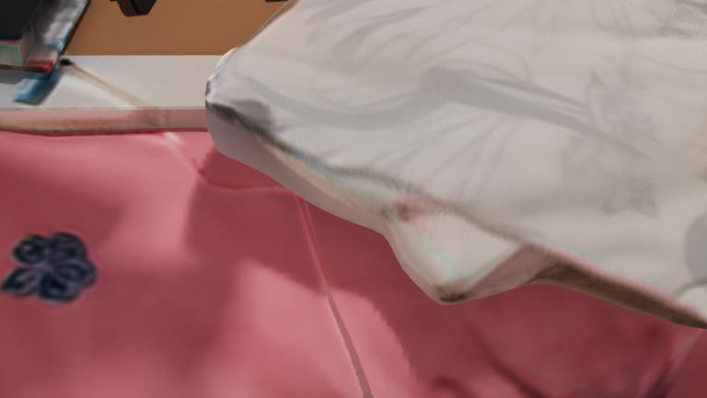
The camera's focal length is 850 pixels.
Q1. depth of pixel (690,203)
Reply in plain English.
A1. Roughly 32.7 centimetres from the viewpoint.

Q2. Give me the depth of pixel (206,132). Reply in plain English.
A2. I'd say 38.4 centimetres.

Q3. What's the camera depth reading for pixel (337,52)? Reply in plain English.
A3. Depth: 34.7 centimetres.

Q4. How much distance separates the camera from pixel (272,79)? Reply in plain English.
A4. Around 33.0 centimetres.

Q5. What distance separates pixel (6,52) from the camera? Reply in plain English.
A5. Approximately 37.8 centimetres.

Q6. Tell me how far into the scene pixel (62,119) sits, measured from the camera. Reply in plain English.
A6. It's roughly 37.7 centimetres from the lens.

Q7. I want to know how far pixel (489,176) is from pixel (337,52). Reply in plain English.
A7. roughly 8.4 centimetres

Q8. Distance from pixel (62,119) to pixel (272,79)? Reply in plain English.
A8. Looks like 10.9 centimetres.

